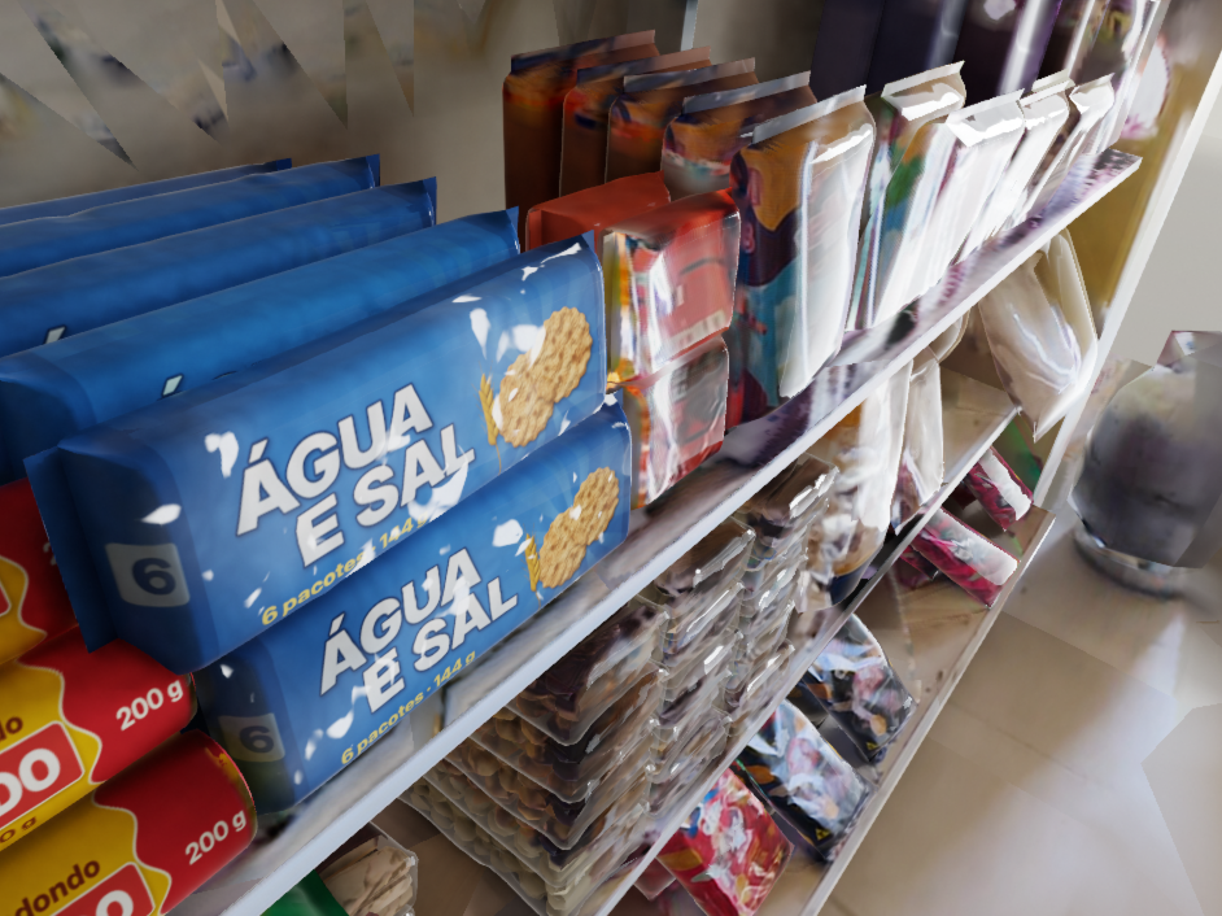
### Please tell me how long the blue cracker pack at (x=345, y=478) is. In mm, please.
242 millimetres

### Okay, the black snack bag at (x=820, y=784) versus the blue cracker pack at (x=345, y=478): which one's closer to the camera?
the blue cracker pack

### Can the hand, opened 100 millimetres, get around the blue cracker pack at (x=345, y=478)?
yep

